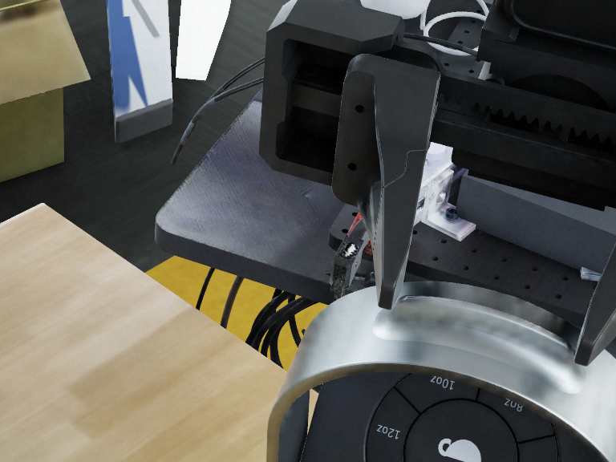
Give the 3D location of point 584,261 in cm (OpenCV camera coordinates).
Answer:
(22.0, 2.4, 107.2)

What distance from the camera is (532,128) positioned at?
1.439 ft

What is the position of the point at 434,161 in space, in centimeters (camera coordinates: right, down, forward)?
(10.4, -5.7, 111.1)

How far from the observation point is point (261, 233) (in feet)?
3.603

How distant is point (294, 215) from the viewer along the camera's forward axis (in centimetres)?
112.2

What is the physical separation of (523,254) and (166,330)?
29.6cm

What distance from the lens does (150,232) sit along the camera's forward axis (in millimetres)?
2303

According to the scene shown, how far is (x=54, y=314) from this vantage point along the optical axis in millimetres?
1016

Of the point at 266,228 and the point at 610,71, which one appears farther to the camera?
the point at 266,228

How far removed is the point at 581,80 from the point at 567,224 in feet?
2.127

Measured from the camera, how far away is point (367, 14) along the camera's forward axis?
0.428m

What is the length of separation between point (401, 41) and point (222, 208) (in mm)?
698

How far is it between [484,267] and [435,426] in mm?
616

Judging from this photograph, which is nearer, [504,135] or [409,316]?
[409,316]

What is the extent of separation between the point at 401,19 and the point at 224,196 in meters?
0.712

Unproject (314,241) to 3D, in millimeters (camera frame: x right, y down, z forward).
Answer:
(6, 9, 1096)

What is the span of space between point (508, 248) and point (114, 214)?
133.4cm

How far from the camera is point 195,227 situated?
109.5 centimetres

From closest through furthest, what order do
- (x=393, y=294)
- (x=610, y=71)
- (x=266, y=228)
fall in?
1. (x=393, y=294)
2. (x=610, y=71)
3. (x=266, y=228)

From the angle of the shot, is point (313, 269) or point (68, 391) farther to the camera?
point (313, 269)

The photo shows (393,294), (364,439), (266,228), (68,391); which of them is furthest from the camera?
(266,228)

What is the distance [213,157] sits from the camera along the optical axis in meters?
1.177

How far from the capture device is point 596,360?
39.8 centimetres
